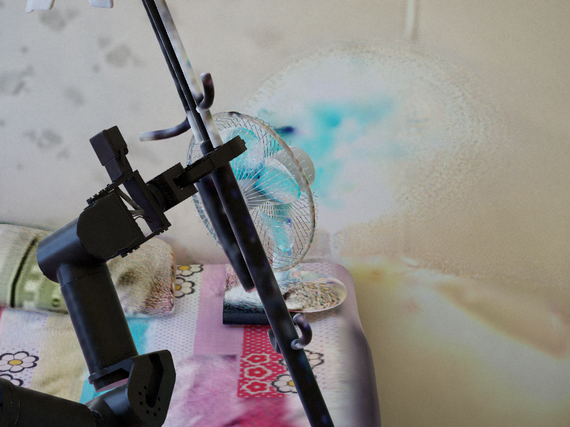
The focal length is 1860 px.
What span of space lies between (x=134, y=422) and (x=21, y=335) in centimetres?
124.8

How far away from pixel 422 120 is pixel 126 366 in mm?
1530

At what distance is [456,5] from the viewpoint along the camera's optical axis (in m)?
3.871

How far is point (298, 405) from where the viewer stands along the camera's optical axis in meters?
3.459

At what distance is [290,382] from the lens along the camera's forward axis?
3.556 meters

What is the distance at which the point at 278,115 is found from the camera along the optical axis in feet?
12.970

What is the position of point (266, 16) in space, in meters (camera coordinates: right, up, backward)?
(-0.038, 0.411, -3.875)

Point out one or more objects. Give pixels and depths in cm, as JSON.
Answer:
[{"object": "black metal coat rack", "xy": [250, 250], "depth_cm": 283.1}]

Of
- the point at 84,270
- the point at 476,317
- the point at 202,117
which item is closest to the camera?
the point at 84,270

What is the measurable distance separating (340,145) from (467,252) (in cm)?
37.5

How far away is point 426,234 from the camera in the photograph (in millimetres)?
4055

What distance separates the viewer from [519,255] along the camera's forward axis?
13.371 ft

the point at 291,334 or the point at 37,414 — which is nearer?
the point at 37,414

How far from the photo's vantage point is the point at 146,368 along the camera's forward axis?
257.8cm

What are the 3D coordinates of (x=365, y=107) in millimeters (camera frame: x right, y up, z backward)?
(171, 227, -3949)

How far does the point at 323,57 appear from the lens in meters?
3.908

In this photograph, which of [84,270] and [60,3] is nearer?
[84,270]

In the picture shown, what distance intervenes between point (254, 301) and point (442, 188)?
499 mm
